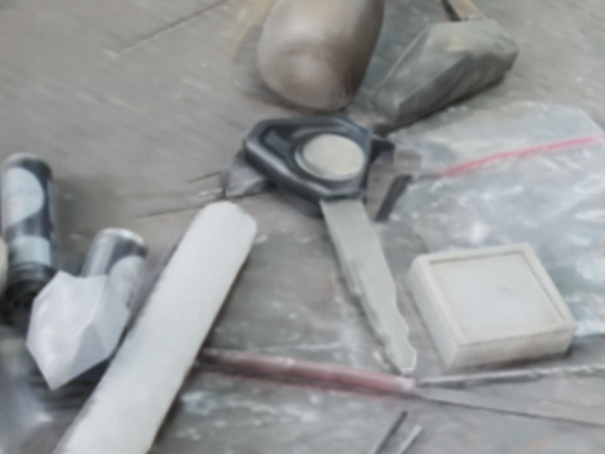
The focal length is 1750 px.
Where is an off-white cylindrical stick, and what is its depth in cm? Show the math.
Pixel: (191, 297)
Opposite edges: (84, 406), (150, 446)
Size in the image = √((150 - 84)² + (446 - 406)²) = 77 px
Actual size ≈ 1.6 cm
Depth = focal length · actual size / size in the image = 1750 · 1.6 / 77 = 36.4 cm
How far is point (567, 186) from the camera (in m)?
0.46
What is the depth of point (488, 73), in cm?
48.0
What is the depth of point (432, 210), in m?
0.44
